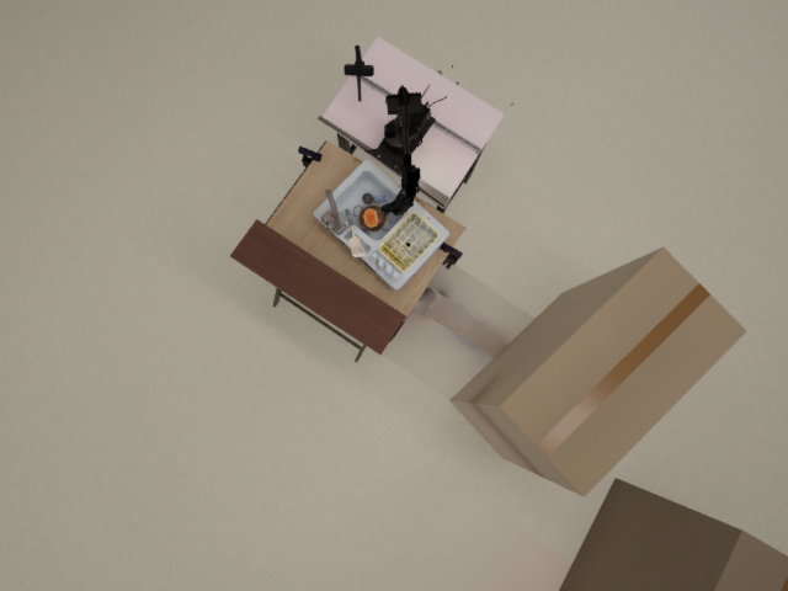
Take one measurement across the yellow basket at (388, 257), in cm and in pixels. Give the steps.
True span ≈ 18.8 cm
Edge pixels: (390, 262), (428, 221)
Span in the image = √((428 − 390)² + (262 − 221)²) = 56 px
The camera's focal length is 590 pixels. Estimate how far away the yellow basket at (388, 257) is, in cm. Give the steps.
Depth = focal length × true span ÷ span in the image = 590 × 18.8 ÷ 56 = 198.1 cm
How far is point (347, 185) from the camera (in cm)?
199.9
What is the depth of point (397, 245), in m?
2.011
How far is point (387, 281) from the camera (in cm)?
195.8
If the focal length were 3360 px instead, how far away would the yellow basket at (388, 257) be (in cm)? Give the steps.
Depth = focal length × true span ÷ span in the image = 3360 × 18.8 ÷ 56 = 1128.0 cm
